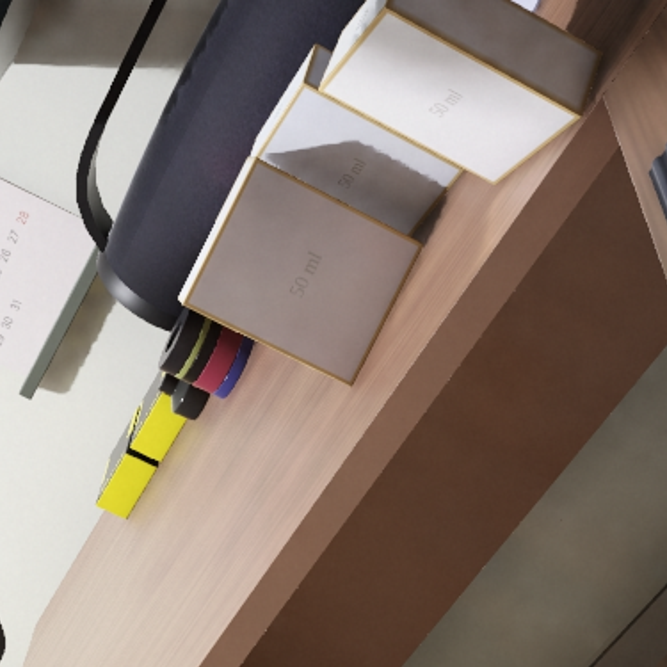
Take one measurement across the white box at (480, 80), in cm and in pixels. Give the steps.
True size ≈ 13.6 cm
Endpoints: (356, 13), (568, 128)
Apparent size = √((568 − 356)² + (128 − 13)²) = 241 px
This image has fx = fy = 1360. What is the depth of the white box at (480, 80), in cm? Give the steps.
Distance from the camera = focal length × true size ÷ apparent size = 1360 × 13.6 ÷ 241 = 76.7 cm
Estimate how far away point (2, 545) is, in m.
1.826
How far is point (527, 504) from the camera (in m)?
1.683
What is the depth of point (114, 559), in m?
1.521
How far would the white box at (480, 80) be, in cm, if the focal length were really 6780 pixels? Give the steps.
Distance from the camera = focal length × true size ÷ apparent size = 6780 × 13.6 ÷ 241 = 382.6 cm
